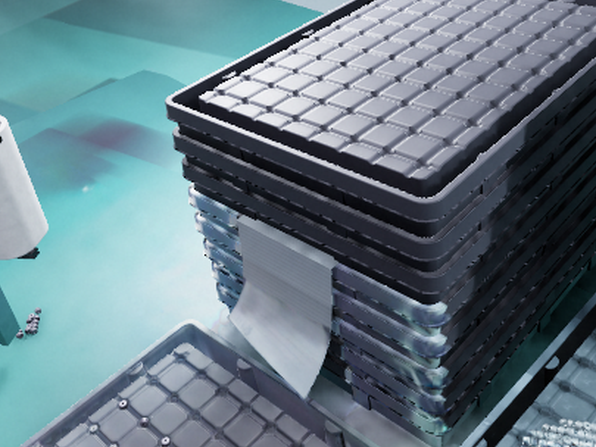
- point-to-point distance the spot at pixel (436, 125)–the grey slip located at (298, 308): 15cm.
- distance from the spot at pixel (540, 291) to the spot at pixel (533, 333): 6cm.
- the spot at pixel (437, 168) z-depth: 36cm.
